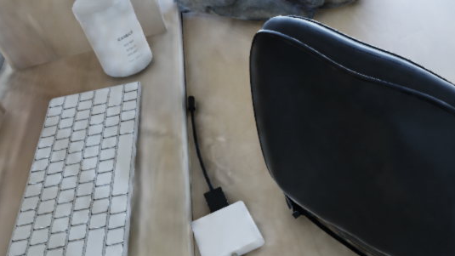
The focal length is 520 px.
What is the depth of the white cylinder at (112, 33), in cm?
65.3
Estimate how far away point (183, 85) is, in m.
0.650
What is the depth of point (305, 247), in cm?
46.0
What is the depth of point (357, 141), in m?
0.337
